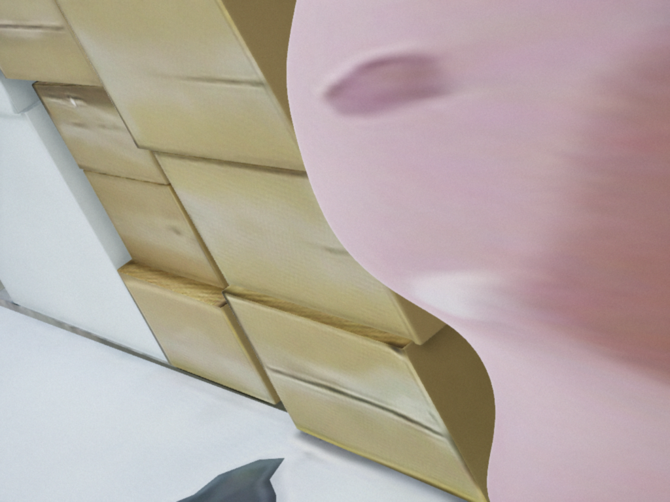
- Find the distance between the point at (176, 295) and the point at (44, 363). (Unit: centimetres) Round it.
- I get 24 centimetres.
- does the point at (44, 363) sit further than 80 centimetres away from the lens
Reply YES or NO.
- YES
- closer to camera: the point at (22, 440) or the point at (394, 427)?
- The point at (394, 427) is closer.
- Tell me whether the point at (251, 0) is closer to the camera than the point at (209, 395). Reply YES or NO.
- YES
- The point at (209, 395) to the point at (394, 427), how far? (Unit: centimetres) Round it.
- Just about 24 centimetres.
- Tell me the distance from the viewpoint to the point at (97, 222). (Unit: centimetres) Round it.
- Close to 113 centimetres.
- what is distance between the point at (22, 440) and the point at (251, 0)
(Unit: centimetres) Round it.
- Best guess: 51 centimetres.
- So how far away from us is the point at (176, 295) in this picture? (Unit: centimetres) Round it.
- Somewhere near 107 centimetres.
